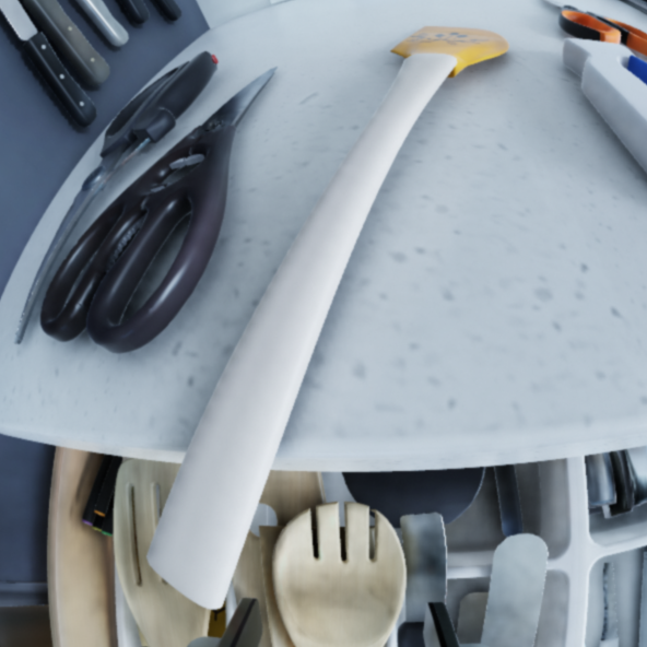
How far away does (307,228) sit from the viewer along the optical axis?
0.290 feet

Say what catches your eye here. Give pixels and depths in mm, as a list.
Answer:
- kitchen scissors (110,273): 108 mm
- wooden slotted spoon (362,602): 125 mm
- black scissors (191,79): 195 mm
- kitchen knife (78,110): 227 mm

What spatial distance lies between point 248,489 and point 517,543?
0.139m

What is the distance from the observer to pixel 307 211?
0.367 feet

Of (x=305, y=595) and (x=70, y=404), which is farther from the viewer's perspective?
(x=305, y=595)

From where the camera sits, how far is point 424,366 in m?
0.077

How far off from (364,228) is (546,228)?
5.3 centimetres

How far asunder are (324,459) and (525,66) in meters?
0.211

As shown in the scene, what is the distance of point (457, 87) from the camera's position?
133 mm

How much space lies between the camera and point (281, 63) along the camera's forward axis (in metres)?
0.204

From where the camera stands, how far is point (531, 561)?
0.120 meters

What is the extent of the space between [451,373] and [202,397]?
6.3 centimetres

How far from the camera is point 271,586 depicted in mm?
138

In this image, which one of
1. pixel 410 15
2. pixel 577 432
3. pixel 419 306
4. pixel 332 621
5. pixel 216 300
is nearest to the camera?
pixel 577 432

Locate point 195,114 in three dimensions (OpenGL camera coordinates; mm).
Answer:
(-86, 137, -196)

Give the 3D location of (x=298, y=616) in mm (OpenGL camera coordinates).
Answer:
(-15, -134, -125)

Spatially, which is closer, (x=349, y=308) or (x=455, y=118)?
(x=349, y=308)

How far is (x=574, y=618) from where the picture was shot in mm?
97
